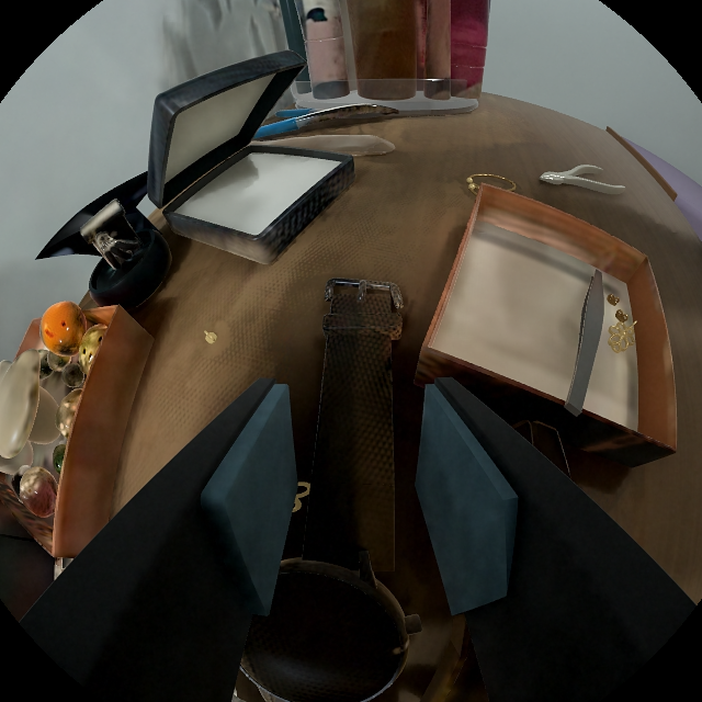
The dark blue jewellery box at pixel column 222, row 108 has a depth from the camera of 100 mm.
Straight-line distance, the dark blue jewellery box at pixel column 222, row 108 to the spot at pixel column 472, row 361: 158 mm.
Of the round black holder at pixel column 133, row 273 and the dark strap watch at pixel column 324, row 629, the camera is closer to the dark strap watch.
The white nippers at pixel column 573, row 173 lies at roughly 140 mm from the camera.
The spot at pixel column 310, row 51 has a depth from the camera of 170 mm.
